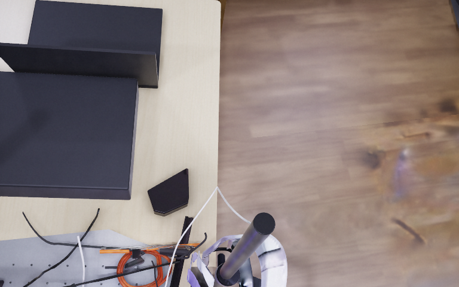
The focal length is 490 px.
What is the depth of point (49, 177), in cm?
114.2
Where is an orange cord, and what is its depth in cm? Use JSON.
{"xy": [120, 263], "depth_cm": 113.9}
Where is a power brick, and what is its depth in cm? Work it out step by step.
Pixel: (173, 192)
Edge pixels: (151, 205), (188, 186)
Span in the image = sqrt((188 - 151)^2 + (205 - 186)^2) = 42 px
Real span ≈ 10.3 cm
Distance from the camera = focal length * real span / span in the image = 490 * 10.3 / 42 = 120.2 cm
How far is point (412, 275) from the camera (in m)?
2.00
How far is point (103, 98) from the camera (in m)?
1.24
